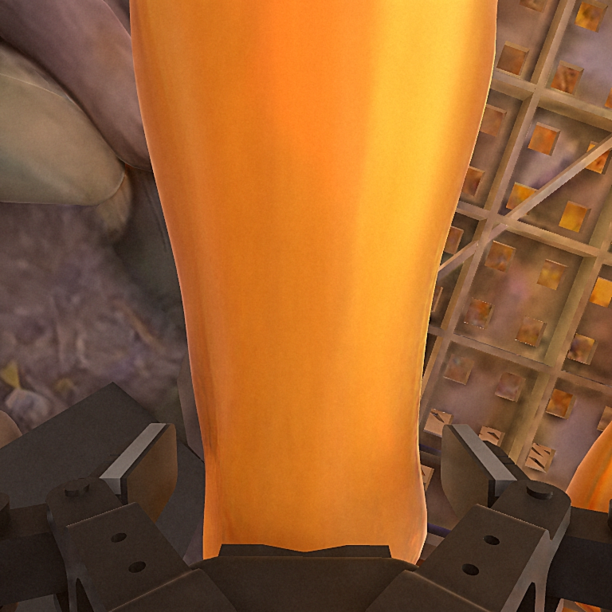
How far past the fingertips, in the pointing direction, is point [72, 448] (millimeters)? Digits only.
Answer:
164
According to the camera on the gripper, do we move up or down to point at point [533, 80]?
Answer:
up
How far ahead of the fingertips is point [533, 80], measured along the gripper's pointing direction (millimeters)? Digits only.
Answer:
16
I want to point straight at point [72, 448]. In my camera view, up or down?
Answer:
down
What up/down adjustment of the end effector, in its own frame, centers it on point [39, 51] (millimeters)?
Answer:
221 up
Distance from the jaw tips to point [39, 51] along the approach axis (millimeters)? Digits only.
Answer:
232
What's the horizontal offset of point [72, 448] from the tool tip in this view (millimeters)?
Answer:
173 to the left
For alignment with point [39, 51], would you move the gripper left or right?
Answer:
left
